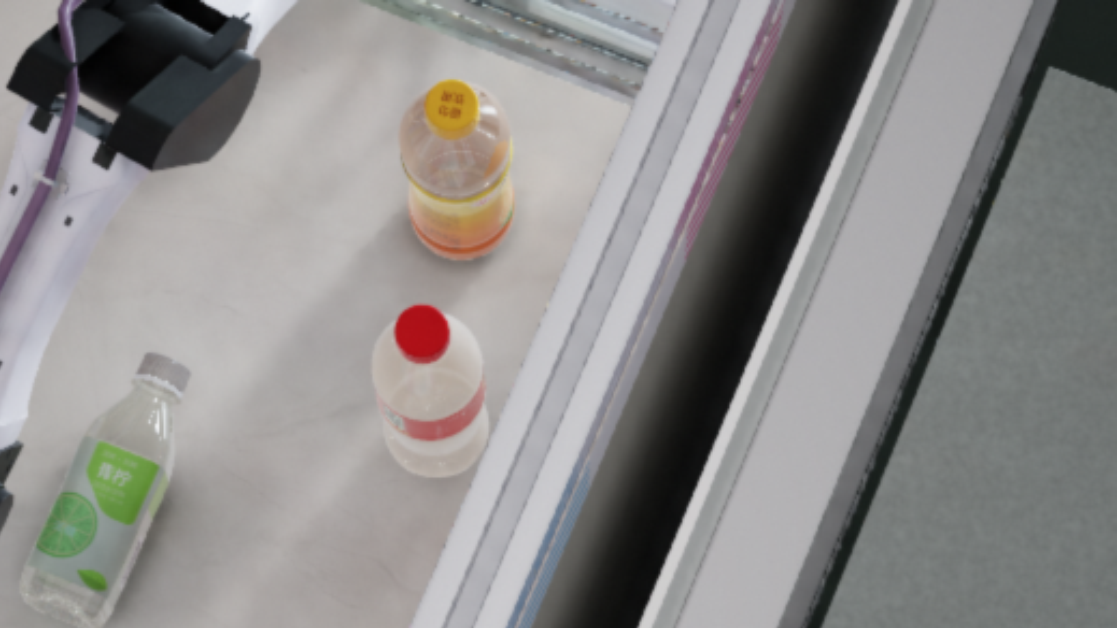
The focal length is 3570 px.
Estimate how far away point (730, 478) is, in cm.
122.4
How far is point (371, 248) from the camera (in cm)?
216.6
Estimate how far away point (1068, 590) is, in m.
2.106
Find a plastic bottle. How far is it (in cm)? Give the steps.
Location: (95, 553)
Endpoints: (56, 617), (161, 380)
Size in the image = sqrt((161 - 56)^2 + (617 - 380)^2) = 259 px
Physical size ≈ 15.3 cm
Distance from the camera = focal length * physical size / size in the image = 3570 * 15.3 / 259 = 210.9 cm
